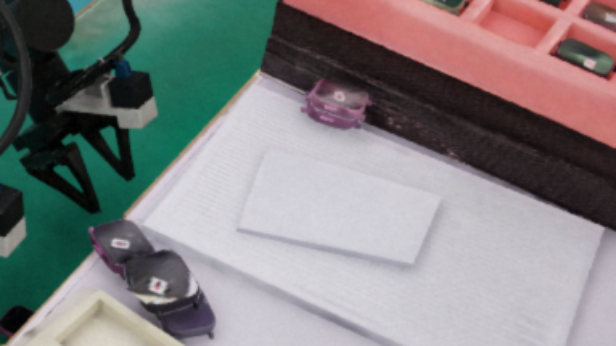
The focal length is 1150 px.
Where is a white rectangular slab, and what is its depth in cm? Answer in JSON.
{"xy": [322, 193], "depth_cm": 87.7}
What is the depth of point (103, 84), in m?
1.048
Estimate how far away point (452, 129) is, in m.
0.944
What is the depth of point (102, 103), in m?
1.069
